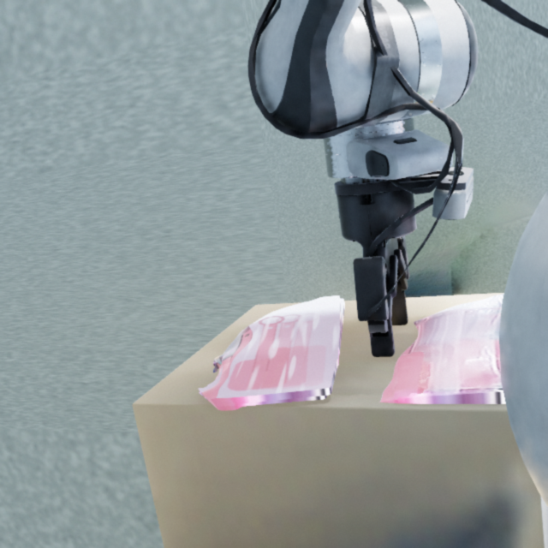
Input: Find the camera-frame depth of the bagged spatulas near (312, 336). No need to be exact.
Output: 70 cm
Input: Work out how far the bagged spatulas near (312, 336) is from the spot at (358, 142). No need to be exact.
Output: 21 cm
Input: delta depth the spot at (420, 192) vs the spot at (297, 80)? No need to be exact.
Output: 8 cm
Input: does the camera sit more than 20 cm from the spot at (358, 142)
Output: yes
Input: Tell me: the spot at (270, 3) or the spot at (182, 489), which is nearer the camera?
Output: the spot at (270, 3)
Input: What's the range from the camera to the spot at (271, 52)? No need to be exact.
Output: 49 cm
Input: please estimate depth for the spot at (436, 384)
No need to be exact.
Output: 55 cm
